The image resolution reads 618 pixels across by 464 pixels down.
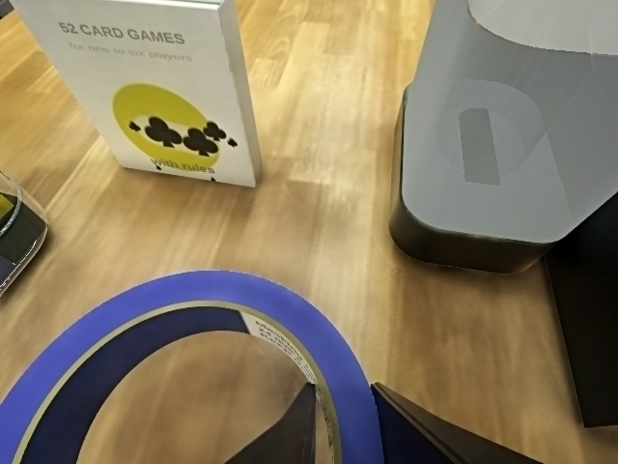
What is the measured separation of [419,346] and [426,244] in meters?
0.047

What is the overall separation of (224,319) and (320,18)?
312mm

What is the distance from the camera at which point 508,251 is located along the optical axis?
0.507 ft

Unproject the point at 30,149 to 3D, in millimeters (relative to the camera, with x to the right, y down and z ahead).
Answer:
(-185, -55, 225)

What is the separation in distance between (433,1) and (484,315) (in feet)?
1.070

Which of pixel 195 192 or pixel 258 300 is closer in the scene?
pixel 258 300

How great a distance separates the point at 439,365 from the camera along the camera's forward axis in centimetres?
15.0

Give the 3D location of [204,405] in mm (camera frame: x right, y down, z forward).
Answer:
(-44, 72, 142)

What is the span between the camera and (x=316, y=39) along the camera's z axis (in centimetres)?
30.1

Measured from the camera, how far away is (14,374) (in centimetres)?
14.8

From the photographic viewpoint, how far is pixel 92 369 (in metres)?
0.100

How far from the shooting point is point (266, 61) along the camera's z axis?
0.282 m

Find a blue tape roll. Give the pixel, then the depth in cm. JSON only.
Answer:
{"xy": [50, 429], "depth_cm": 9.2}

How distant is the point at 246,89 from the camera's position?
0.165 meters

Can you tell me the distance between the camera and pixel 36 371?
0.310 feet

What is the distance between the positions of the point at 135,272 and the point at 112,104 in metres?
0.086

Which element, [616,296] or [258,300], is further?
[616,296]

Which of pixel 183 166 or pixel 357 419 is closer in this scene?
pixel 357 419
